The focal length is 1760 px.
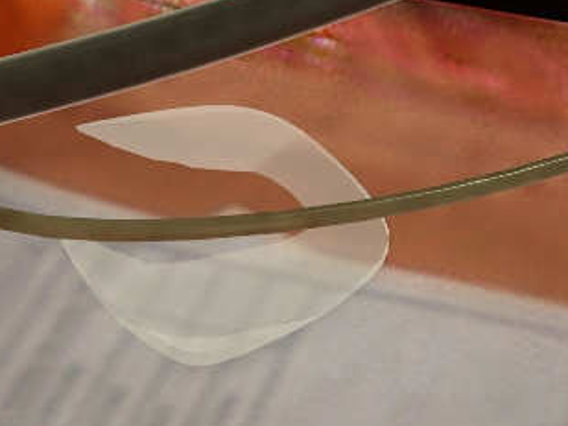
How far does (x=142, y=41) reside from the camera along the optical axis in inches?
3.45

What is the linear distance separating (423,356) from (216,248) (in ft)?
0.108

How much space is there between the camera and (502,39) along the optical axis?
0.247 m

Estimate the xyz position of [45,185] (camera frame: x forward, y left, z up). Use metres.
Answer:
(0.234, 0.032, 0.004)

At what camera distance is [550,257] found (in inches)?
8.79

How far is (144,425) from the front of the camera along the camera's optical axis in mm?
201

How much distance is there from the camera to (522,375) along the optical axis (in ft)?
0.672

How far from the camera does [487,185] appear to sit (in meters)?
0.079

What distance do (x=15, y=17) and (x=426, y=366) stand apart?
0.087 meters

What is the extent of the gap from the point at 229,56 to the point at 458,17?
0.539 feet

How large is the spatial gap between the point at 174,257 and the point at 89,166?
2.2 centimetres

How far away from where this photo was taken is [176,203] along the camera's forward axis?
0.764 ft

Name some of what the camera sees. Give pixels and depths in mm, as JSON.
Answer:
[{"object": "clear lens", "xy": [238, 297], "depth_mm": 216}]

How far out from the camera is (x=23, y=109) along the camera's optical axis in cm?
8.9

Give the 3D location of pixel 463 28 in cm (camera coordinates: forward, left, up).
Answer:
(24.8, -2.5, 2.6)
